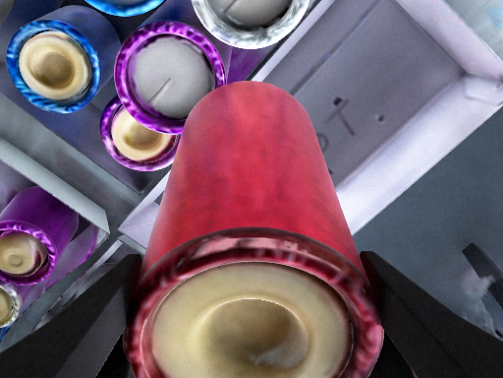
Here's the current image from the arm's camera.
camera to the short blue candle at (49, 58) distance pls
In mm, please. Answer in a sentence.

In camera coordinates, the short blue candle at (49, 58) has a depth of 279 millimeters.

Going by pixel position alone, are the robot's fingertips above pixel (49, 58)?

No.

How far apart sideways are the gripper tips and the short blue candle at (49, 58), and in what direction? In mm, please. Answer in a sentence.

The left/right displacement of the short blue candle at (49, 58) relative to the tool tip is 109 millimeters left.

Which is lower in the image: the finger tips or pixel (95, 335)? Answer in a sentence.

In the image, pixel (95, 335) appears lower than the finger tips.

